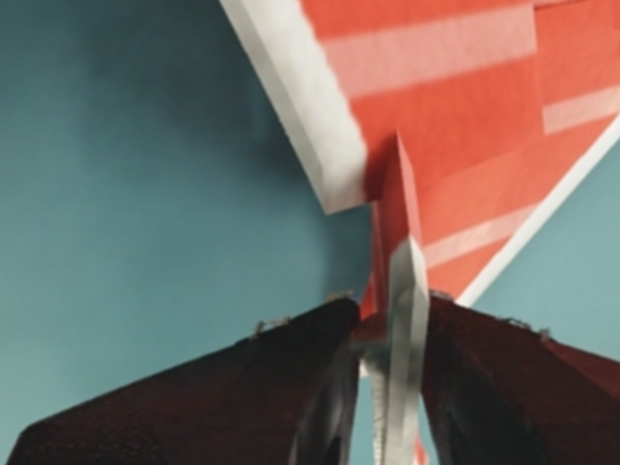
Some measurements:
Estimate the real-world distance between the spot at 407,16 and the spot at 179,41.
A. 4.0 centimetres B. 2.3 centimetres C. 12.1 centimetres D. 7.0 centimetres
A
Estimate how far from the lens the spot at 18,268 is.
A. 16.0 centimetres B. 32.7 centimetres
A
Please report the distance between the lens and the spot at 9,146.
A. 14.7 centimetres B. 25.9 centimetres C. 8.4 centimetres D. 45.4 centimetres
A
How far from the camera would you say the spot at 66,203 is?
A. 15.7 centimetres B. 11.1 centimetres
A
